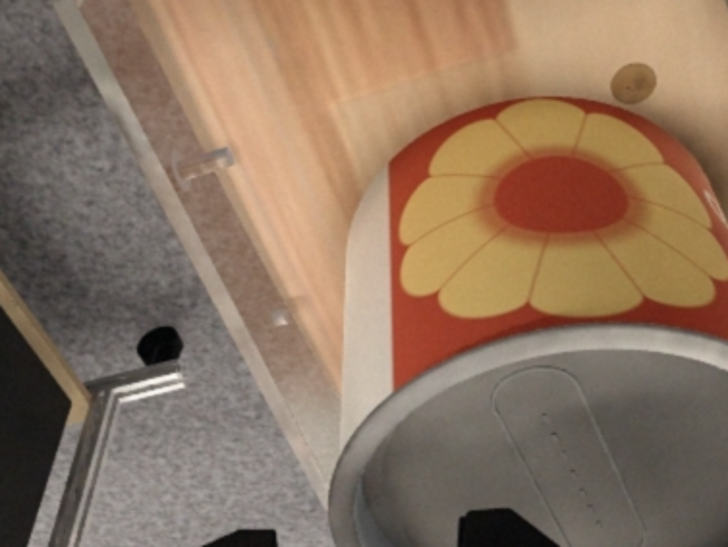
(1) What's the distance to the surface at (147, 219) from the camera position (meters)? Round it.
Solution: ~0.91 m.
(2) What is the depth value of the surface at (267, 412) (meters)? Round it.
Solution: ~1.06 m.
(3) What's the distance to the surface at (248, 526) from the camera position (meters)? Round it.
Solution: ~1.18 m.
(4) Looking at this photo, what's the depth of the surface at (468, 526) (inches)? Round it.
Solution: ~5 in.
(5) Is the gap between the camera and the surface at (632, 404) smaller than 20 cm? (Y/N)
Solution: Y.
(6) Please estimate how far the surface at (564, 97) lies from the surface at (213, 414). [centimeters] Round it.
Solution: ~94 cm.
